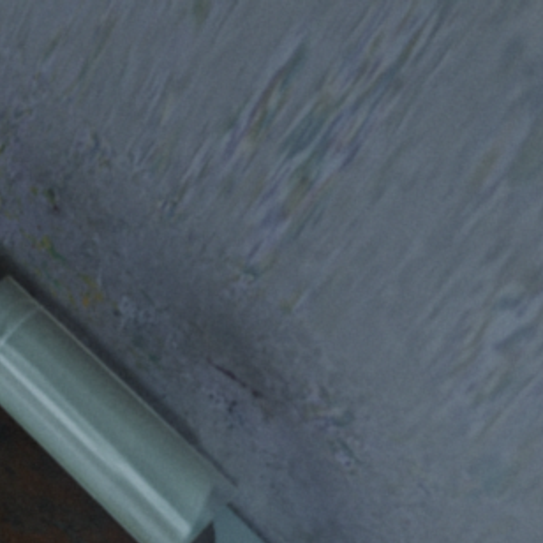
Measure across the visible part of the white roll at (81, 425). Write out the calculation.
Physical span ≈ 10.9 cm
Edge pixels: (53, 456), (121, 382)
Span in the image = √((121 − 53)² + (456 − 382)²) = 100 px
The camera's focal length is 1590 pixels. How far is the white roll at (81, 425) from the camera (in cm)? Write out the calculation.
Distance from the camera = focal length × physical span / span in the image = 1590 × 10.9 / 100 = 173.3 cm
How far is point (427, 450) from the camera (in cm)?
153.7
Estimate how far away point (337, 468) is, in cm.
162.4
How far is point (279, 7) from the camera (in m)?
1.427
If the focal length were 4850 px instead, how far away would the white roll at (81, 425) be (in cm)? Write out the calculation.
Distance from the camera = focal length × physical span / span in the image = 4850 × 10.9 / 100 = 528.6 cm
